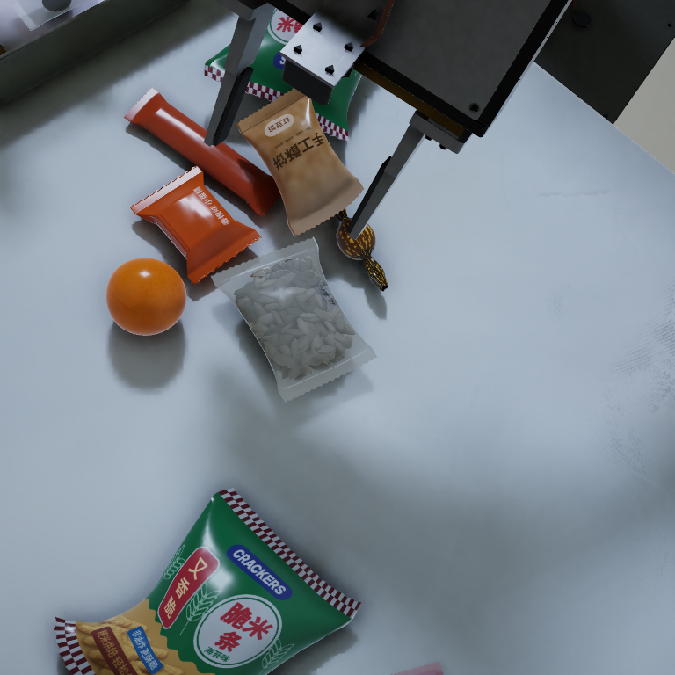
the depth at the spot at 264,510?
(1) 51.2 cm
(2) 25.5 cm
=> 1
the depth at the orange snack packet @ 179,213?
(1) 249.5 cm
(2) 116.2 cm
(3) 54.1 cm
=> 3
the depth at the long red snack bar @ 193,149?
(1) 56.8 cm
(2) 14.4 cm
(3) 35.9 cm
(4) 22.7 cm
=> 1
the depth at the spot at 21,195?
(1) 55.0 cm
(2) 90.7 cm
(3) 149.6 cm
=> 1
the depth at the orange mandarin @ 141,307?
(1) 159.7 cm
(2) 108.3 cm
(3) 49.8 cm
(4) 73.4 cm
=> 3
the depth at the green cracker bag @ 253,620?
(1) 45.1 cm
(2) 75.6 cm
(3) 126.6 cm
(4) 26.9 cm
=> 1
